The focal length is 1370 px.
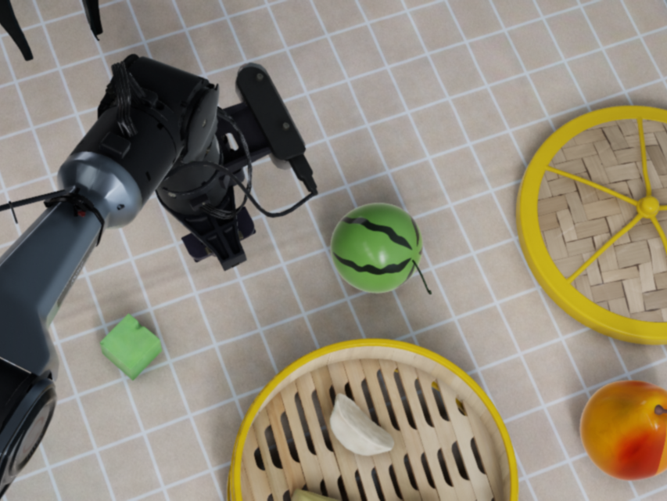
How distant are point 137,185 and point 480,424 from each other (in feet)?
1.237

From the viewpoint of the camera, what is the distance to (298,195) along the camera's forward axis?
3.832ft

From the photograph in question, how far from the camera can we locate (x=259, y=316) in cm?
112.6

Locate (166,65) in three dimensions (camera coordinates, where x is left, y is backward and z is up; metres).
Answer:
(0.112, -0.914, 0.124)

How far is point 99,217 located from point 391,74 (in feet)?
1.480

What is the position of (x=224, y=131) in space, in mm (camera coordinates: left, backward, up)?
(83, -1029, 89)

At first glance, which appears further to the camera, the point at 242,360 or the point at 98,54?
the point at 98,54

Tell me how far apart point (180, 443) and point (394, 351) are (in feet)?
0.608

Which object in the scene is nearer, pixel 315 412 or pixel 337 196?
pixel 315 412

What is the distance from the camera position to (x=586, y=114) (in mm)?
1203

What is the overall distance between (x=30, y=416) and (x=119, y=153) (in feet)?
0.599

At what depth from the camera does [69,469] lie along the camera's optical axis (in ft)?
3.499

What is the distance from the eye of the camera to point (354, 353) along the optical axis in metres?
1.081

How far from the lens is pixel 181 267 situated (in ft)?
3.719

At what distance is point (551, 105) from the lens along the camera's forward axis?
48.12 inches

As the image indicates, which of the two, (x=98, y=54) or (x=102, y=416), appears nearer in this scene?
(x=102, y=416)

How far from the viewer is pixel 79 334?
110.6 centimetres
